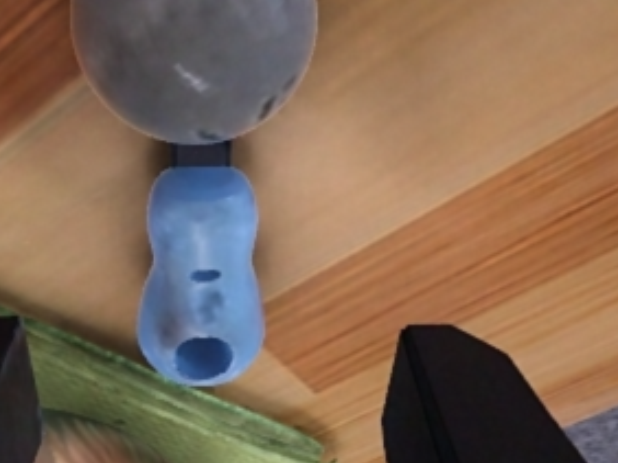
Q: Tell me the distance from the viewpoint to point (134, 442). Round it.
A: about 16cm
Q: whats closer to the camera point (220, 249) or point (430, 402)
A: point (430, 402)
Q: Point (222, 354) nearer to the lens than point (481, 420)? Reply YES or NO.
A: NO
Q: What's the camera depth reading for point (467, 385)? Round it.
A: about 9cm
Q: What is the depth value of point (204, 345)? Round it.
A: about 14cm
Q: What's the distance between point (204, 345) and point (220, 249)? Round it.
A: about 3cm
